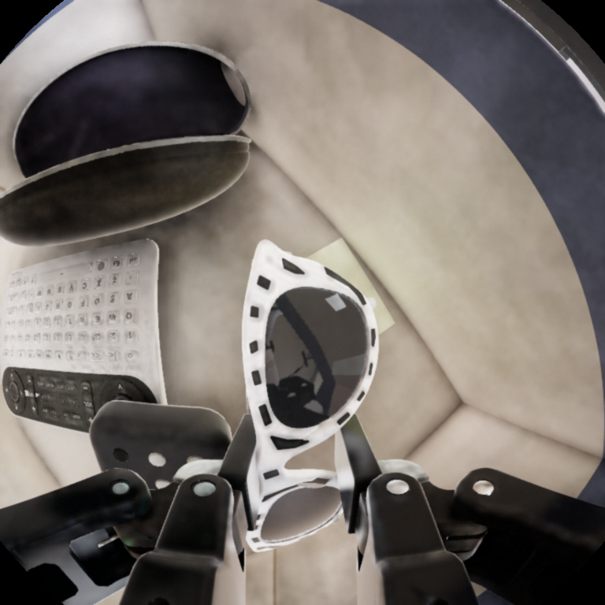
### Range to the spot at (179, 428)?
The spot at (179, 428) is at a depth of 2.9 inches.

### how far between the spot at (179, 428) and the white keypad @ (88, 309)
As the crow flies, the spot at (179, 428) to the white keypad @ (88, 309) is 2.8 inches.

### Estimate the extra distance from the camera to the white keypad @ (88, 309) compared with the white sunglasses @ (319, 387).
Along the optical axis, the white keypad @ (88, 309) is offset behind the white sunglasses @ (319, 387) by 0.9 inches.

### depth from camera for the spot at (436, 290)
The z-distance from the camera to the spot at (436, 290) is 3.5 inches.

### Work out how far the spot at (68, 217) is from the camera's viewpoint.
The depth of the spot at (68, 217) is 2.5 inches.

### So how far away from us is the black case @ (160, 113) in this picture?
The black case @ (160, 113) sits 4.0 inches from the camera.

### Camera-to-spot at (149, 399) range?
In camera coordinates, the spot at (149, 399) has a depth of 3.6 inches.

### The spot at (83, 285): more than 8 inches from the lens or not? Yes or no?
no

